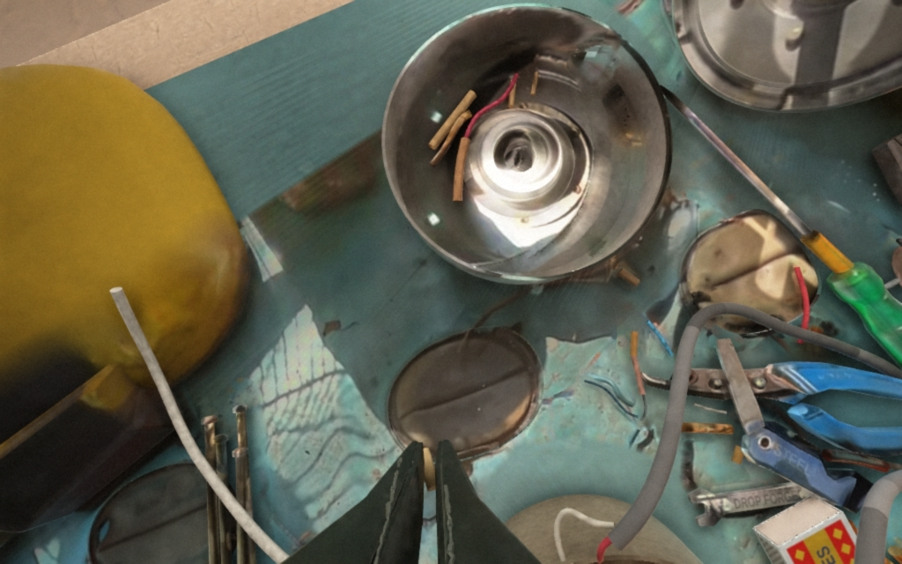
Prompt: Is the small silver open ended spanner located at the right of the gripper, in this picture? Answer yes or no.
Response: Yes

Prompt: Along the approach direction, how far must the gripper still advance to reach the blue handled wire stripper at (787, 389)?
Response: 6.5 cm

Prompt: What is the projected distance from the fingertips to the red wire scrap at (466, 144) along the approach direction?
Response: 14.0 cm

Prompt: Is the small silver open ended spanner beyond where the jaws end up after a 2 cm advance along their pointing direction? Answer yes or no.
Response: Yes

Prompt: Operator check: the red wire scrap at (466, 144) left or right of TCP?
Response: Right

Prompt: Need to know: does aligning with the blue handled wire stripper at (787, 389) require a leftward move of the jaws? Answer yes or no.
Response: No

Prompt: hmm, the grey cable at (642, 503)... left of my hand or right?
Response: Right

Prompt: how far in front of the tool tip is the grey cable at (642, 503), along the approach
Response: 0.7 cm

